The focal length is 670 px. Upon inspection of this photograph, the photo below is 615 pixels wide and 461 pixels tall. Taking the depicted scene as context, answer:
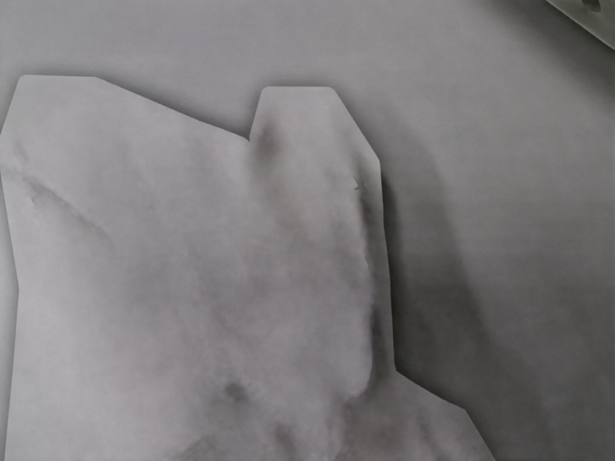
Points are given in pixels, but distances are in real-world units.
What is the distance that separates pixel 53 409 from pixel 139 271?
1.8cm

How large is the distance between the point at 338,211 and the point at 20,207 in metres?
0.038

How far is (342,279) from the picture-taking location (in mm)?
67

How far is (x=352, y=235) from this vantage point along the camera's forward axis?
69 millimetres

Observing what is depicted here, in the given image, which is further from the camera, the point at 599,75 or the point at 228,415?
the point at 599,75

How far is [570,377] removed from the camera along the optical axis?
80 millimetres

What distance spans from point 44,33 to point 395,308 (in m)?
0.058

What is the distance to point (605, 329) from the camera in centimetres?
8.1

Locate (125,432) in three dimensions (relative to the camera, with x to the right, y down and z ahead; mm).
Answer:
(-18, 20, 68)

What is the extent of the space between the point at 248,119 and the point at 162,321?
0.030m

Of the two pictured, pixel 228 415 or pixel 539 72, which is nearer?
pixel 228 415

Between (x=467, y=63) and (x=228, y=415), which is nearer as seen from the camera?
(x=228, y=415)

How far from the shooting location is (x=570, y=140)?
0.085m

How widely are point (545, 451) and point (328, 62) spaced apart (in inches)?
2.15

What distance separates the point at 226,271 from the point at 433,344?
0.028 m

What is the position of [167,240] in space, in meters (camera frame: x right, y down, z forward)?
(-0.015, 0.001, 0.073)

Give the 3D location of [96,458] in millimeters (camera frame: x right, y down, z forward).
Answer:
(-22, 24, 69)

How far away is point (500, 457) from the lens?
0.258 ft

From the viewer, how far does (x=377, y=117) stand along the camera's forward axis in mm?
86

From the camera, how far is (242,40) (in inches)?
3.46

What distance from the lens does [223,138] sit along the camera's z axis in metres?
0.076
